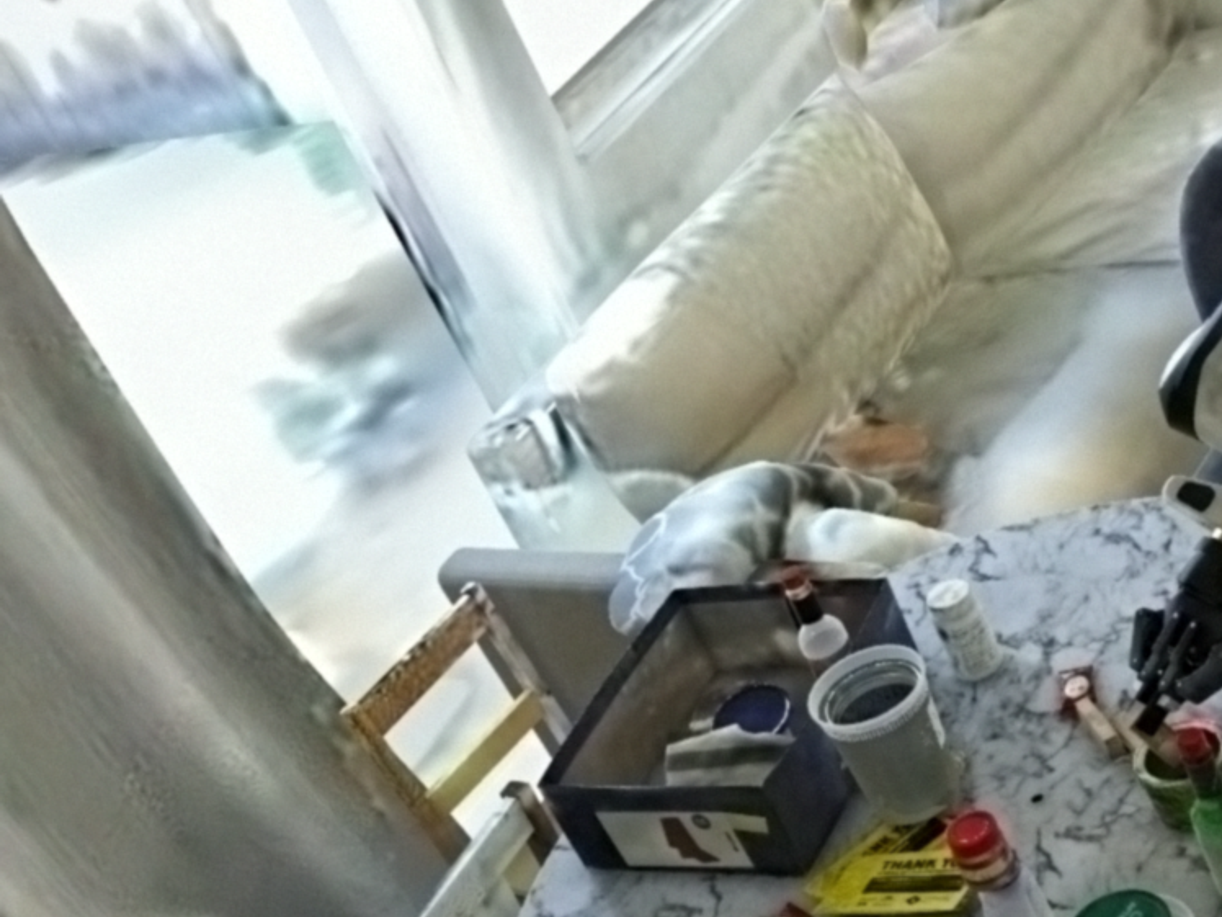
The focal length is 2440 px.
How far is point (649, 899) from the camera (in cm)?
239.2
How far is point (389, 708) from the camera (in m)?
3.234
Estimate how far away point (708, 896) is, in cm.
236.1
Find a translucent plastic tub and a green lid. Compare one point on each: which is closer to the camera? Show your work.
Translucent plastic tub: pixel (899, 742), depth ≈ 223.6 cm
Green lid: pixel (1128, 914), depth ≈ 192.7 cm
Depths: 192.7 < 223.6
Closer: green lid
